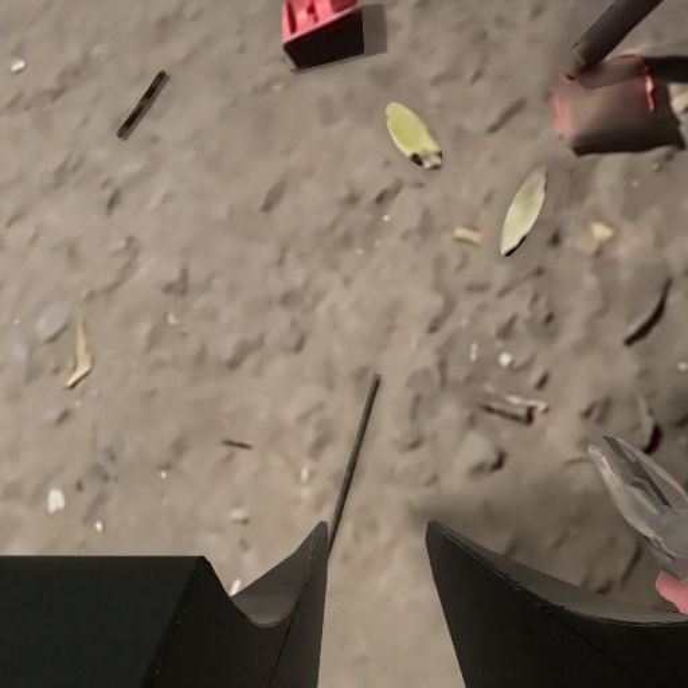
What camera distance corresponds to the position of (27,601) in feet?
0.064

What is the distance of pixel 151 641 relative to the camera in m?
0.018

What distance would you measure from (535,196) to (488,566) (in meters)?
0.208

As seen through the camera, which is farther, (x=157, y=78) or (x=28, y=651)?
(x=157, y=78)

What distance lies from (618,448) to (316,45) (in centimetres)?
30.5

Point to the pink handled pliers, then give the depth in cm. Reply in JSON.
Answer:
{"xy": [661, 491], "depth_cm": 15.9}

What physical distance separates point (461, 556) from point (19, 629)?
0.318 ft

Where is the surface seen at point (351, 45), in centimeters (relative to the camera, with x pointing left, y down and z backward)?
(-0.5, -20.3, -21.5)

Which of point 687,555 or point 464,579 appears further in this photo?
point 687,555

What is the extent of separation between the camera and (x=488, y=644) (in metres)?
0.074

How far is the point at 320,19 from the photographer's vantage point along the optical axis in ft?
0.663

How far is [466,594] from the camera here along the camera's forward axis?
0.085 meters

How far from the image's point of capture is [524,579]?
6.6cm

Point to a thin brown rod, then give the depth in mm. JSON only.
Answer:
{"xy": [362, 432], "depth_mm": 188}

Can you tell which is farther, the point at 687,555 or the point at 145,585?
the point at 687,555

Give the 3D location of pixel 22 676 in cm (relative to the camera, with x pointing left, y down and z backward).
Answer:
(1.7, 1.7, -1.6)

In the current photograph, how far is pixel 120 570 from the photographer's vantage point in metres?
0.021

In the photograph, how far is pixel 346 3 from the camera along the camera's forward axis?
0.647 feet

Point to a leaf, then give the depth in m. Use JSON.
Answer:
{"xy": [519, 207], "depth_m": 0.197}

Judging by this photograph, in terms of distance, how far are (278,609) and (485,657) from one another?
0.196ft
